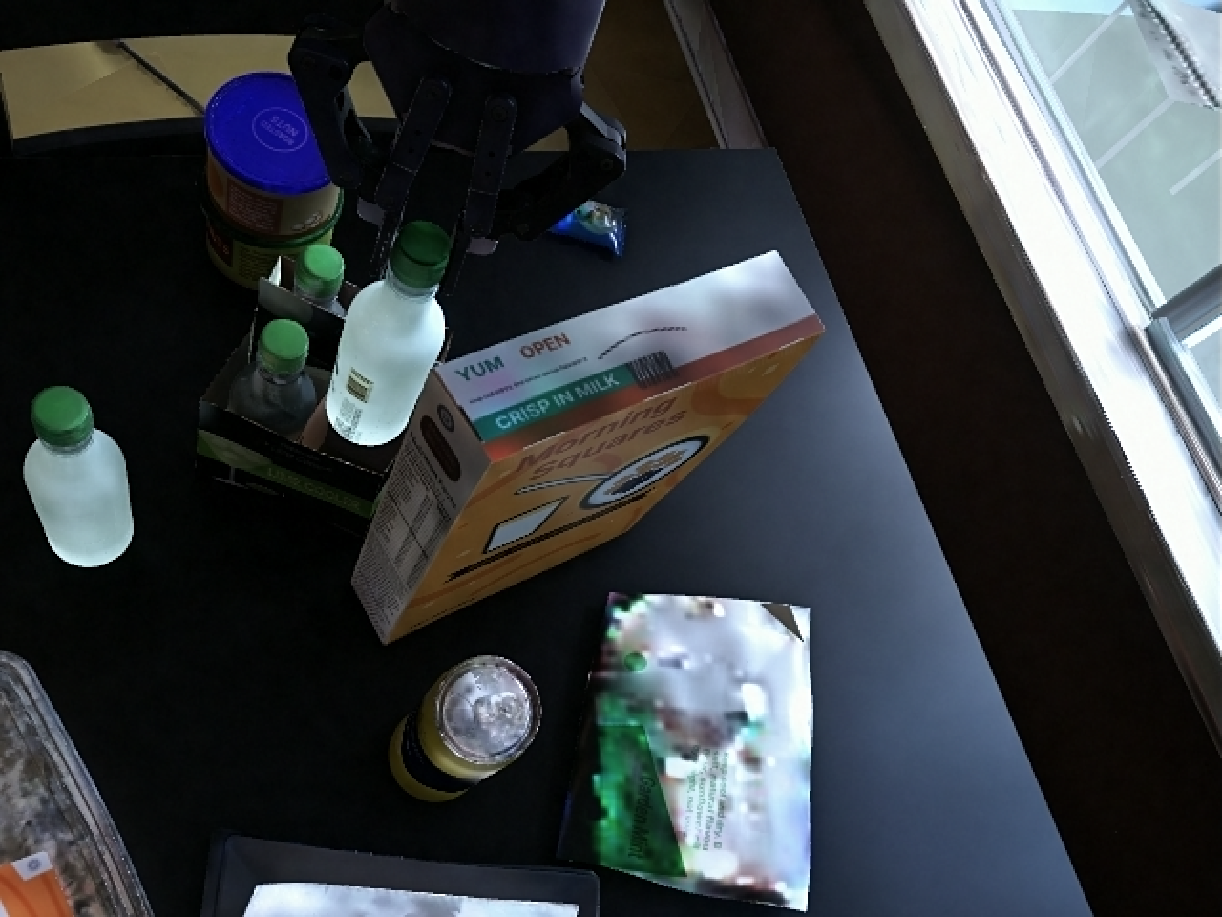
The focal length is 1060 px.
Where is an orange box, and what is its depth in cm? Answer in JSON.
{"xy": [701, 358], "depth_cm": 48.5}
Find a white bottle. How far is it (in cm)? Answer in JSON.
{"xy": [400, 360], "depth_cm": 50.7}
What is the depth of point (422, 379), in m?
0.54
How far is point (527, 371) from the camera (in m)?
0.45
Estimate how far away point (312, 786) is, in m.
0.62
